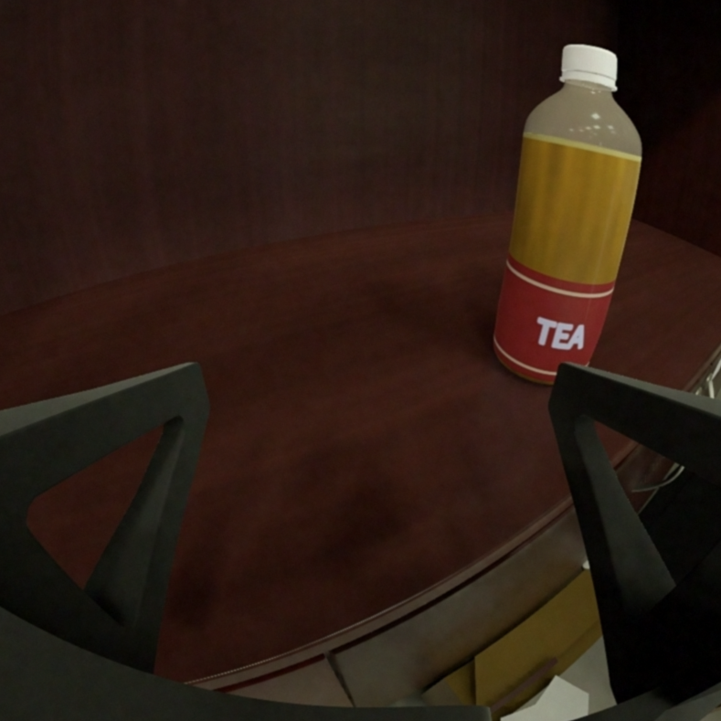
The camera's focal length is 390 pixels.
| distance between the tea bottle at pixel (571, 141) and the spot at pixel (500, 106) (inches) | 16.8 |
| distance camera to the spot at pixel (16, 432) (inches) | 1.4 |
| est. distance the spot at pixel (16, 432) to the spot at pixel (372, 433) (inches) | 6.4 |
